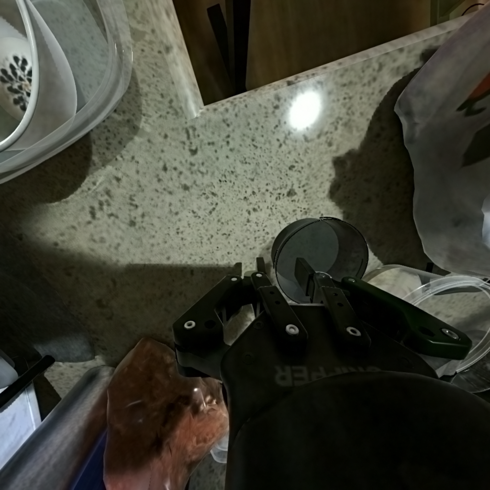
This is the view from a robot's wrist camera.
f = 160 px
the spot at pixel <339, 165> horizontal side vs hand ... Right.
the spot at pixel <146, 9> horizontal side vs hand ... Left.
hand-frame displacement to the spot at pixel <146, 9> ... Left by 12.5 cm, then up by 23.0 cm, then forward by 4.5 cm.
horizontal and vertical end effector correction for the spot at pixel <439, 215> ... Right by 17.1 cm, then up by 5.0 cm.
